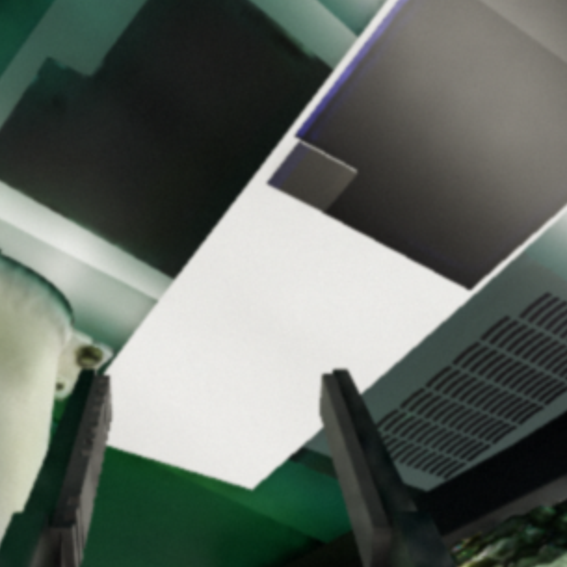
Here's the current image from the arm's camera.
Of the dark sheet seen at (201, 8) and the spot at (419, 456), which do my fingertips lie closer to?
the dark sheet seen at (201, 8)
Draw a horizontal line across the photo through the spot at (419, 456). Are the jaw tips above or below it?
above
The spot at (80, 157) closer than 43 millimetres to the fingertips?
no
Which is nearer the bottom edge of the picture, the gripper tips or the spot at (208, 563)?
the spot at (208, 563)
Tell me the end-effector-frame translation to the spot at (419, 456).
right: 107 millimetres, down: 124 millimetres, forward: 144 millimetres
